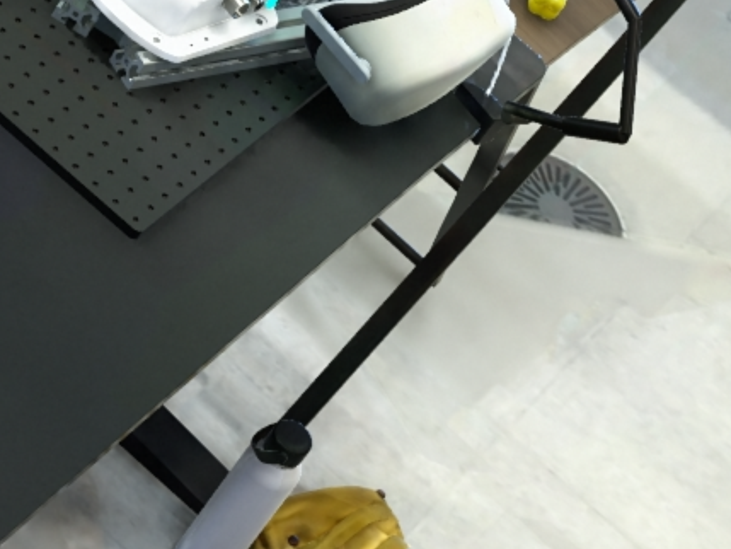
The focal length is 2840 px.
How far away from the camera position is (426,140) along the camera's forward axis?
9.642 feet

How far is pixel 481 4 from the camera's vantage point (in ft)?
9.39

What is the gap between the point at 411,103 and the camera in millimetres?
2844

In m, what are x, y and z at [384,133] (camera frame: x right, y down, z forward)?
(0.019, -0.144, 2.916)

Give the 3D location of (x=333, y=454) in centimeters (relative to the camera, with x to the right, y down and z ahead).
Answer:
(-4.2, 23.3, 369.3)

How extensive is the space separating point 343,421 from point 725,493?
599mm

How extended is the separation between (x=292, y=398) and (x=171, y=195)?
3.454 ft

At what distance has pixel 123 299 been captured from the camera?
102.65 inches

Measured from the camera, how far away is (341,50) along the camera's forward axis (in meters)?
2.79

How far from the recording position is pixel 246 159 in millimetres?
2799

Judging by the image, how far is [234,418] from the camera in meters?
3.65

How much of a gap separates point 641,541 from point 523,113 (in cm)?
106.1

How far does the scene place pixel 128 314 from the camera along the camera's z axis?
259.8 cm

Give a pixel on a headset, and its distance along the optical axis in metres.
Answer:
[379,55], 2.793 metres

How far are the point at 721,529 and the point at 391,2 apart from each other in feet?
4.50

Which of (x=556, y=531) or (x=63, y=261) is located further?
(x=556, y=531)
